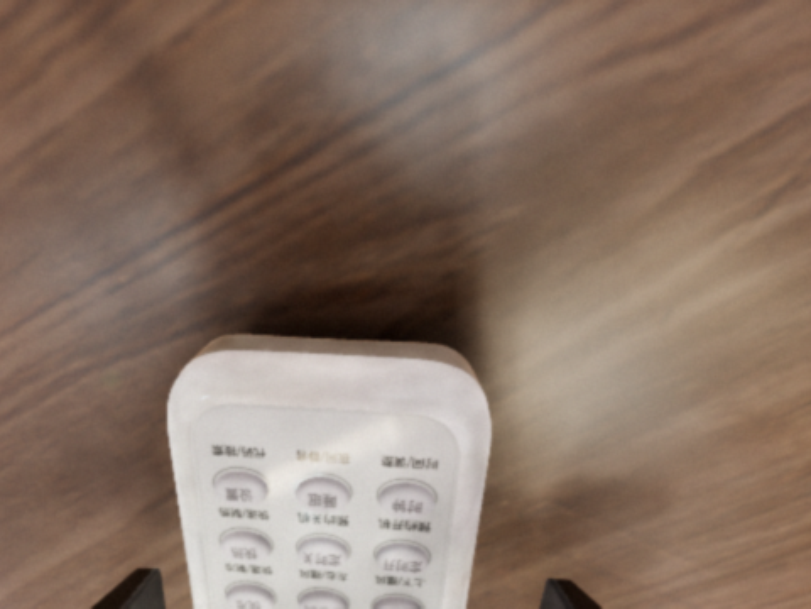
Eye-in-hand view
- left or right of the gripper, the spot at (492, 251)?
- The spot at (492, 251) is positioned to the gripper's right.
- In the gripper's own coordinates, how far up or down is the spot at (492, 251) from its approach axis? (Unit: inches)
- In the end effector's frame, the vertical correction needed to align with the spot at (492, 251) is 2.7 inches up.
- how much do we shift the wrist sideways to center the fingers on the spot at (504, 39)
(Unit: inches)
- In the left-right direction, the spot at (504, 39) is displaced from the claw by 0.9 inches to the right.
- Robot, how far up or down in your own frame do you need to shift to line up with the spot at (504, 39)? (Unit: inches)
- Relative to where the jaws point in the wrist view, the spot at (504, 39) is 4.0 inches up.
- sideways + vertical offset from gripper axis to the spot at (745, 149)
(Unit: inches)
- The alignment correction needed for the spot at (745, 149) in the end effector's frame is 2.4 inches to the right and 3.4 inches up.
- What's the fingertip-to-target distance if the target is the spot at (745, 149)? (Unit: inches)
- From the fingertips, the distance to the spot at (745, 149) comes to 4.1 inches.
